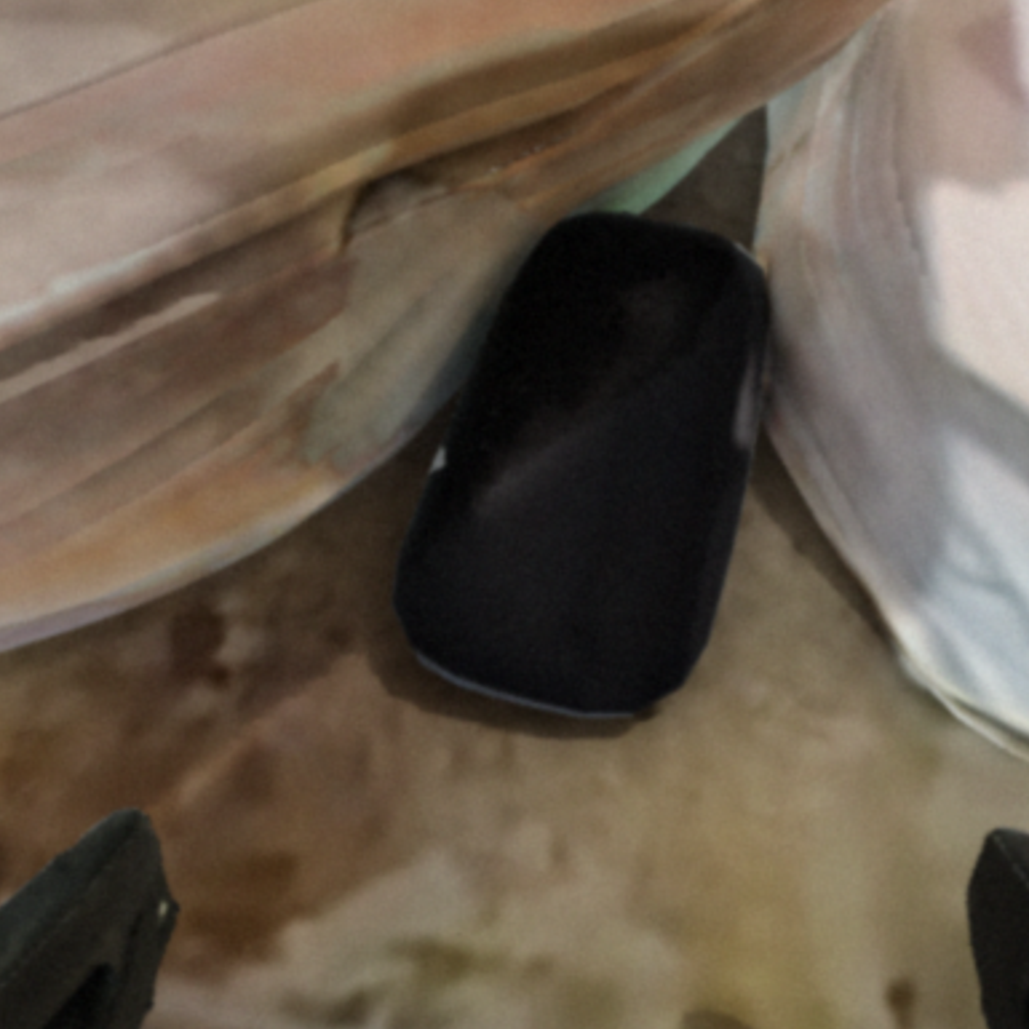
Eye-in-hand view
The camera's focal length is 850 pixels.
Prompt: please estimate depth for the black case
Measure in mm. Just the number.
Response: 159

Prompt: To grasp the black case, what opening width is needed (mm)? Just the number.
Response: 60

